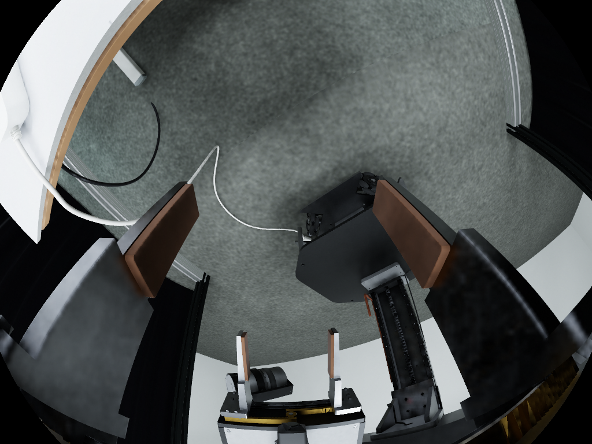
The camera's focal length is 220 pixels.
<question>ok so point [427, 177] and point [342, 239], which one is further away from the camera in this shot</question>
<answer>Point [427, 177].</answer>
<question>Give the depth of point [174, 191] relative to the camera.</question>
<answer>7.3 cm.</answer>
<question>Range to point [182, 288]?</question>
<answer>137.1 cm.</answer>
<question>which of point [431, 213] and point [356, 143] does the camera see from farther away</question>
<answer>Point [356, 143].</answer>
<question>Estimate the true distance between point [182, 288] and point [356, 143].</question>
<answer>139.7 cm.</answer>
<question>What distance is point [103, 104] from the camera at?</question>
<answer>58.2 cm.</answer>
